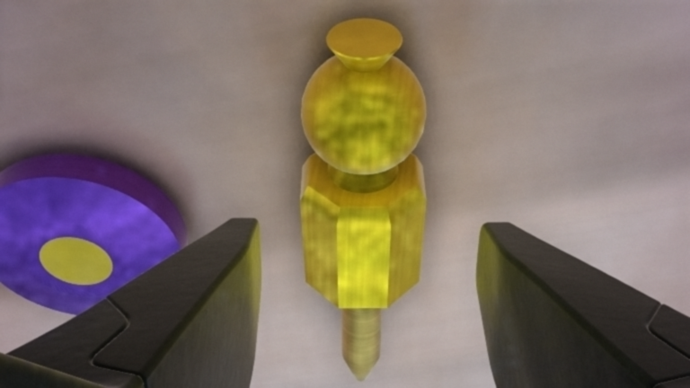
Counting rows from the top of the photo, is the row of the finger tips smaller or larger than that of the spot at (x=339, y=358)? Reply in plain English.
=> The row number is smaller for the finger tips.
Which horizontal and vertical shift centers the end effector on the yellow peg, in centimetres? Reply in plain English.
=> 0.1 centimeters to the right and 0.9 centimeters up to line up with the yellow peg.
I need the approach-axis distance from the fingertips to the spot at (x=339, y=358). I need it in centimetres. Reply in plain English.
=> 4.7 centimeters ahead.
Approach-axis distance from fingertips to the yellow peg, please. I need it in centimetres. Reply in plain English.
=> 0.9 centimeters more.
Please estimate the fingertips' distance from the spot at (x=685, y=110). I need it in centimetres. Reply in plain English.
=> Around 6.1 centimeters to the spot at (x=685, y=110).
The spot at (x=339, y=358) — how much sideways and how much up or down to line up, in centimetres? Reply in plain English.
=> Approximately 0.5 centimeters to the left and 5.2 centimeters down.
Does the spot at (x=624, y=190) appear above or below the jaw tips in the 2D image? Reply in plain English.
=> In the 2D image, the spot at (x=624, y=190) is above the jaw tips.
